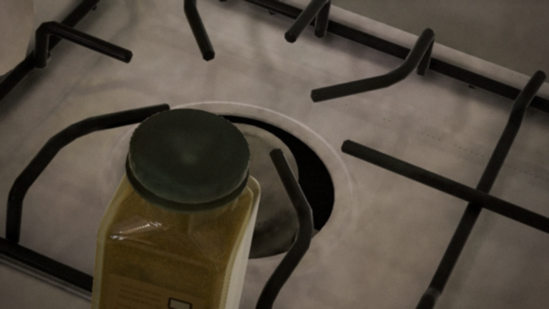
Q1. By how much does the camera's distance to the burner grate at x=309, y=16 exceed its distance to the spot at pixel x=161, y=162?
A1. 219 mm

Q2. How far is the spot at pixel x=134, y=24 from where the picture was taken?
A2. 748 mm

Q3. Which object lies further away from the lens, the spot at pixel x=296, y=265 or the spot at pixel x=116, y=181?
A3. The spot at pixel x=116, y=181

Q4. What's the depth of the spot at pixel x=158, y=91 in this frame?
A4. 713 mm

Q5. Quick one: depth of the spot at pixel x=396, y=46?
A5. 723 mm

Q6. Find the distance between the spot at pixel x=533, y=132 and the camera.
A6. 712 mm

Q7. Checking: how far is the spot at pixel x=134, y=24 from the spot at pixel x=296, y=265?
A7. 234 mm

